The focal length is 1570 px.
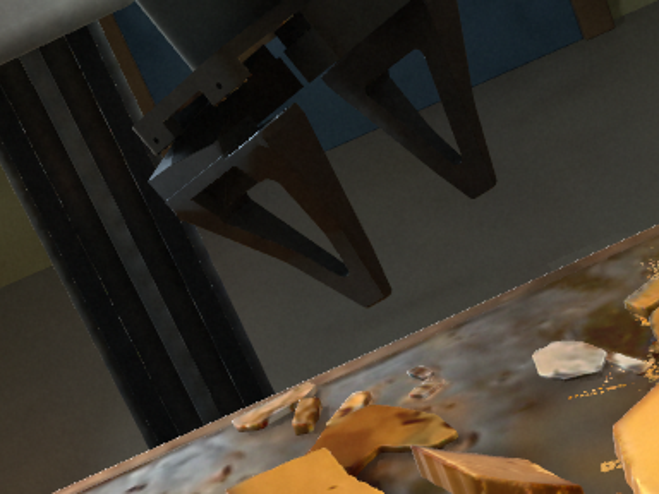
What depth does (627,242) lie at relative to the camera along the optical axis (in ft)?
2.29

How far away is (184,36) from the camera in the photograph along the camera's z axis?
54.7cm

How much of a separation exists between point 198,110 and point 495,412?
0.540ft

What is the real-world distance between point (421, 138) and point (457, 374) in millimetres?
108

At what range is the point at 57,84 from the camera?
3.493ft

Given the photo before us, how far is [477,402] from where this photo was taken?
24.58 inches

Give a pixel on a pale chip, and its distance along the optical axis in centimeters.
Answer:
(574,357), 62.1 centimeters

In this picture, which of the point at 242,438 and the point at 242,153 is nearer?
the point at 242,153

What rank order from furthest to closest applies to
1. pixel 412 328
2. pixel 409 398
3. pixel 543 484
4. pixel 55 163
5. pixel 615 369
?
pixel 412 328 > pixel 55 163 > pixel 409 398 > pixel 615 369 > pixel 543 484

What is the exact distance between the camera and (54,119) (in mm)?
1058

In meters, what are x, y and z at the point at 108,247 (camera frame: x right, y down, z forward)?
(-0.155, 0.001, 1.108)

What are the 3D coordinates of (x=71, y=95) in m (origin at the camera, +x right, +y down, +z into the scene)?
(-0.175, -0.103, 1.069)

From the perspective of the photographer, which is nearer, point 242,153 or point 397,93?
point 242,153

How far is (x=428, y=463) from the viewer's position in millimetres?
531

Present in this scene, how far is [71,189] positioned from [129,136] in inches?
2.26

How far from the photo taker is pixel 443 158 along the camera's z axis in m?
0.60

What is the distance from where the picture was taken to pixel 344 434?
63.3 centimetres

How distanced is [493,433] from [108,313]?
55.2 cm
